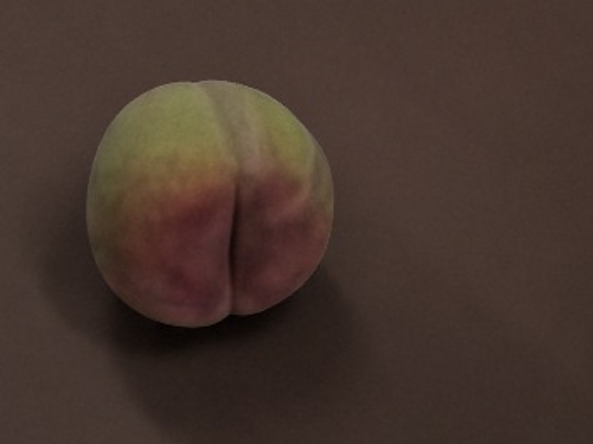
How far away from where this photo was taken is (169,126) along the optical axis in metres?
0.512

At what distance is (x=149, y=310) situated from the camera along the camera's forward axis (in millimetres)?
529

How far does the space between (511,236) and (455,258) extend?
2.3 cm

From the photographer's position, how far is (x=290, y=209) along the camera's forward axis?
521 mm

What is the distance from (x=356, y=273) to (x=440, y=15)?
13.8 cm

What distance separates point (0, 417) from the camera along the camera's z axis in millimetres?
531

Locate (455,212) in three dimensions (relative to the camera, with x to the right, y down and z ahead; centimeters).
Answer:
(5.7, -0.3, 59.3)

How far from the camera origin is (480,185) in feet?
1.974

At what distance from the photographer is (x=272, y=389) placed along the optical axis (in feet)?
1.775

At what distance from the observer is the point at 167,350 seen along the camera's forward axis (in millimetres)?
550

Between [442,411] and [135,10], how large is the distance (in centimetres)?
21.7

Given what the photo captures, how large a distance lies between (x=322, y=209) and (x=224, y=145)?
0.133 feet

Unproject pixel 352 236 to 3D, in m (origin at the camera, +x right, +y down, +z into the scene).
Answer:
(0.020, 0.005, 0.584)

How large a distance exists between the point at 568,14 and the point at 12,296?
0.833ft

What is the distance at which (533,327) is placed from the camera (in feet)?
1.840

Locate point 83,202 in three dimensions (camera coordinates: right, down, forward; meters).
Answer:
(-0.075, -0.007, 0.590)

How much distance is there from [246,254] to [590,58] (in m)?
0.197

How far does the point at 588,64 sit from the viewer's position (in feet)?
2.116
